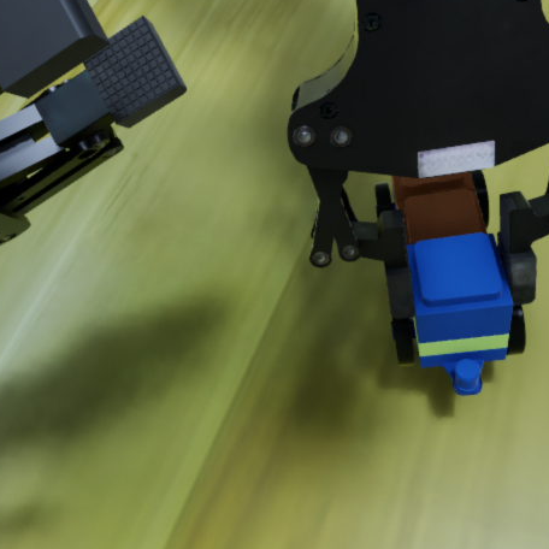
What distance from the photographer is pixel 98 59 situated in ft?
0.464

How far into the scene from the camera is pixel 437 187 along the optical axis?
0.240 meters

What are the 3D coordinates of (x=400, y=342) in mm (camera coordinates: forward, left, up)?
(221, -46, -25)

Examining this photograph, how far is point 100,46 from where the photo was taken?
0.336 feet

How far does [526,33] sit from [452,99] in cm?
2.3

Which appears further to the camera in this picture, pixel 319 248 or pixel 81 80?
pixel 319 248

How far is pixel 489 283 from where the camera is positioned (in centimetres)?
19.5

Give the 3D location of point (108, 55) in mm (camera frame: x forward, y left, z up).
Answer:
(141, 38, 51)

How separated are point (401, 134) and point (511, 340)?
3.62 inches

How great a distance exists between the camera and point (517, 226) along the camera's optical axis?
187 millimetres

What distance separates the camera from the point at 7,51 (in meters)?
0.099

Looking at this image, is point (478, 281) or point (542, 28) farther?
point (478, 281)

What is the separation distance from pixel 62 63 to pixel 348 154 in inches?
3.55

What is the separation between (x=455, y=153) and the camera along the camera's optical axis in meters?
0.169

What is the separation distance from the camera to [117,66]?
0.141 metres

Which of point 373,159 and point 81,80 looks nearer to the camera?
point 81,80
